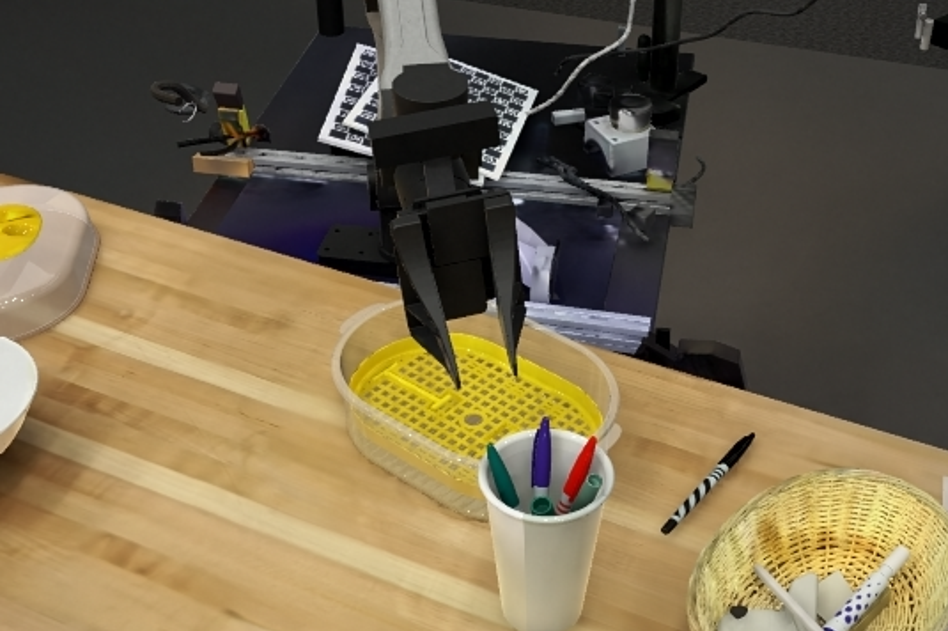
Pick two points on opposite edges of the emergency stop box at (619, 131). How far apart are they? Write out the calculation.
Real size ≈ 10.7 cm
Edges: (616, 175), (622, 93)
Size in pixels = √((622 − 616)² + (175 − 93)²) = 82 px
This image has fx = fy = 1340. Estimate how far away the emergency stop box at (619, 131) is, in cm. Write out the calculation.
Depth = focal length × real size / size in pixels = 1340 × 10.7 / 82 = 174.9 cm
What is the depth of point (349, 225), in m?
1.563
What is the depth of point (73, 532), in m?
1.035
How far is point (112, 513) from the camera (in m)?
1.053
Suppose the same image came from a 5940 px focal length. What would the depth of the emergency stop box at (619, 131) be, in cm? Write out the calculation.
Depth = focal length × real size / size in pixels = 5940 × 10.7 / 82 = 775.1 cm
